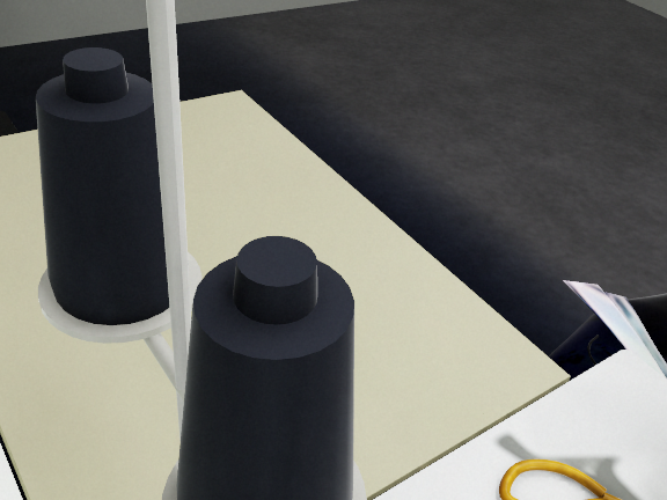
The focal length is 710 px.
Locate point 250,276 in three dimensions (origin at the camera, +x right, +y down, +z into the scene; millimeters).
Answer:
(-22, 7, 189)

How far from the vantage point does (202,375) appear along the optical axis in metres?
0.202

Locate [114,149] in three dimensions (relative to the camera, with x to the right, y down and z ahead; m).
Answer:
(-0.086, -0.039, 0.283)

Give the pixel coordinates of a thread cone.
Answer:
[244, 324]

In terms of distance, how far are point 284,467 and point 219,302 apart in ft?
0.176

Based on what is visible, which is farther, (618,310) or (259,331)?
(618,310)

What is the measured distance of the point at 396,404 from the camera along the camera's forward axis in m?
0.663

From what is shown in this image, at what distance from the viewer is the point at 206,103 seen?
1.092m

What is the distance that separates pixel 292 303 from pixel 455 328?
58.0 cm

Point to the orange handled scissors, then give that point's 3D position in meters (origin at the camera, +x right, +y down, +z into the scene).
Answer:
[506, 487], at (0.145, 0.200, 0.587)

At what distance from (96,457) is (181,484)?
393 mm

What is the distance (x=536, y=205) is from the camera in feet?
7.572

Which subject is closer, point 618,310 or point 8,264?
point 8,264

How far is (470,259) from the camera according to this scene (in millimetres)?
2049

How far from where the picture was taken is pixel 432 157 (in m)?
2.488

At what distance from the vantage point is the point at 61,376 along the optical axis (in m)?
0.659

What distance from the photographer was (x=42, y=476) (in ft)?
1.898

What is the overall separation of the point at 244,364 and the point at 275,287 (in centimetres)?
2.2

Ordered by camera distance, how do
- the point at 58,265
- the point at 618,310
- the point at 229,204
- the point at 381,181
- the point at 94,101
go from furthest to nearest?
the point at 381,181
the point at 618,310
the point at 229,204
the point at 58,265
the point at 94,101
